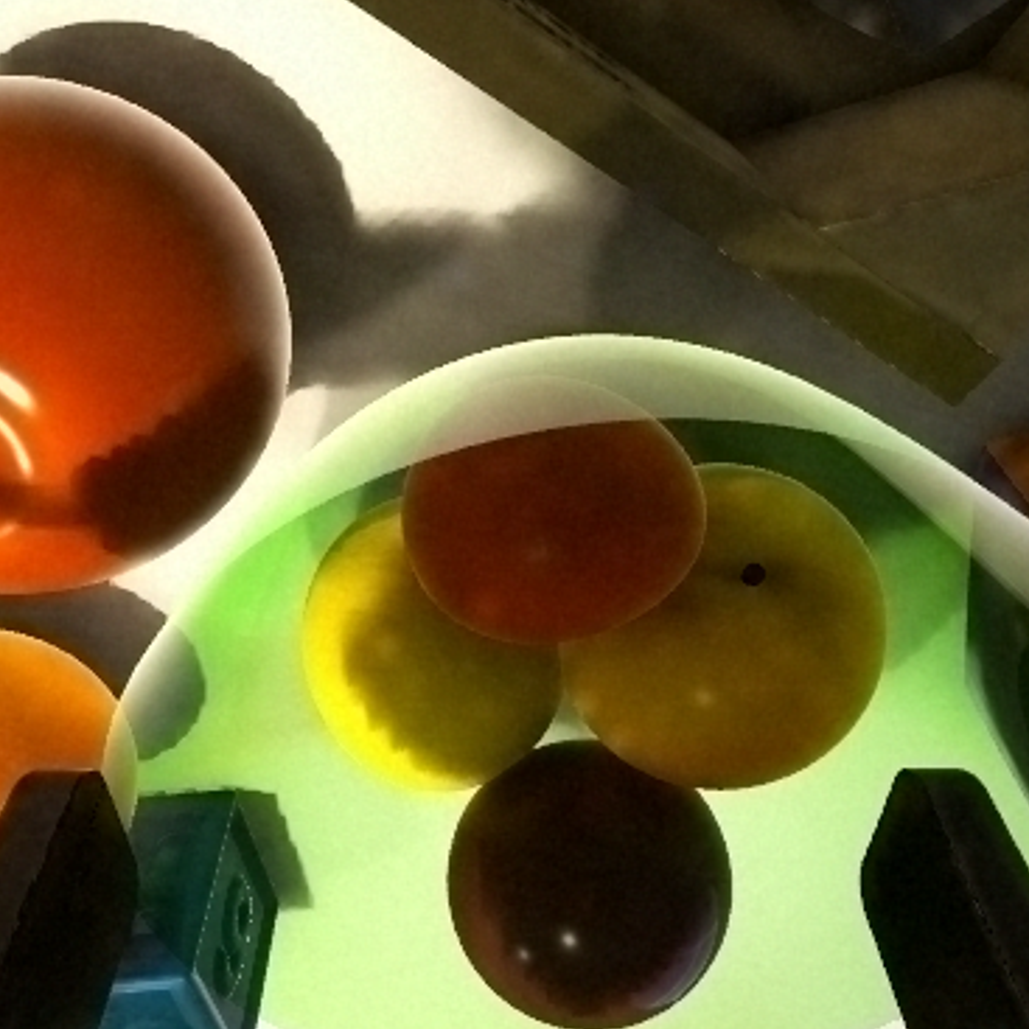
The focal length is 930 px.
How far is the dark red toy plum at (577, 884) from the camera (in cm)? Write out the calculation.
Physical span ≈ 5.1 cm
Endpoints: (457, 823), (714, 955)
Span in the image = √((714 - 457)² + (955 - 823)²) = 289 px
Distance = focal length × physical span / span in the image = 930 × 5.1 / 289 = 16.4 cm
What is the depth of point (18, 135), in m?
0.117
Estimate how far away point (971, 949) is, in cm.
7.6
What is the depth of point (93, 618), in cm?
22.5
